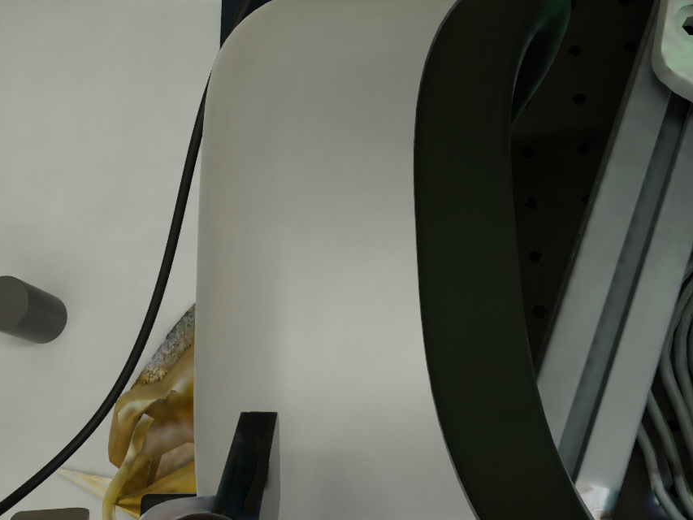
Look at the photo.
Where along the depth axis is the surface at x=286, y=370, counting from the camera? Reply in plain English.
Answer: I'd estimate 20 cm.
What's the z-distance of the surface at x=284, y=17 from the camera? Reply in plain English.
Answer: Around 23 cm.
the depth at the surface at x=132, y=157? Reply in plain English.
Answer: Maybe 123 cm.
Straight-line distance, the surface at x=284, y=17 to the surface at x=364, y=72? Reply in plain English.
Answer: 3 cm or so.
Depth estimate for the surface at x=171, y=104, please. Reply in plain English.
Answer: It's roughly 124 cm from the lens.
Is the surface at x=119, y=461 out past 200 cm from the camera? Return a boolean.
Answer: False
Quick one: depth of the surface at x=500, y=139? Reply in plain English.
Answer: It's 21 cm away.
